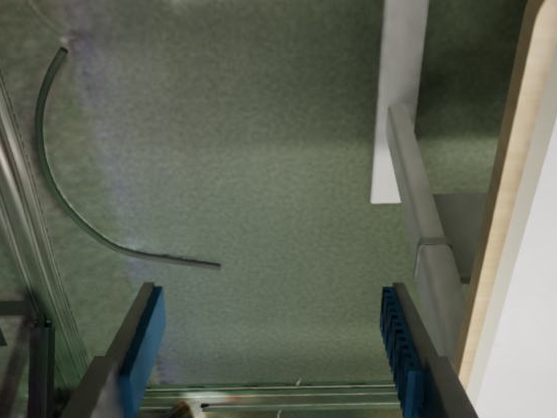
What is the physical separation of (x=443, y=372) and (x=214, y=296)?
1.14 meters

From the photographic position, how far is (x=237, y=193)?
1.11 m

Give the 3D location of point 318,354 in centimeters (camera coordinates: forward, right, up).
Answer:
(138.6, 9.0, -32.5)

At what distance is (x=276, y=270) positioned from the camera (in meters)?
1.22

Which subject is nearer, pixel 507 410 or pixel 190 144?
pixel 507 410

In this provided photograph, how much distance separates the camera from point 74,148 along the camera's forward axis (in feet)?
3.43

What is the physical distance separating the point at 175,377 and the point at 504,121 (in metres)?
1.23

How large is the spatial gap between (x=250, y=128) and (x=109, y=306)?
519mm

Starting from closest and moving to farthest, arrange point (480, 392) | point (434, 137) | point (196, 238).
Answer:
point (480, 392), point (434, 137), point (196, 238)

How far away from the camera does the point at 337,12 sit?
0.91 m

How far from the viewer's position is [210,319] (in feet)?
4.30

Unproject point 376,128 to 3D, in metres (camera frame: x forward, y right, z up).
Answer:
(1.011, 0.159, 0.130)

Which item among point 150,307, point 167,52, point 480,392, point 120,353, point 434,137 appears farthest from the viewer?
point 434,137

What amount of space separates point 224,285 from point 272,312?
12.7 cm

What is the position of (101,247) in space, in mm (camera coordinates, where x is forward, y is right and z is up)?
(1182, -336, -73)

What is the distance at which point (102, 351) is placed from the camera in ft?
4.50

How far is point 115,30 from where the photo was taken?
91.9cm

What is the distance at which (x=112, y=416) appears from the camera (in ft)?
0.51

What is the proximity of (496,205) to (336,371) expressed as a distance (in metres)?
1.12

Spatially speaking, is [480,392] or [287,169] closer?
[480,392]

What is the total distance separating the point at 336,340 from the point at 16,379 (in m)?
0.74

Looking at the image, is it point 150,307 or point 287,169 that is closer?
point 150,307

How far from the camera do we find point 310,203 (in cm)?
112.2
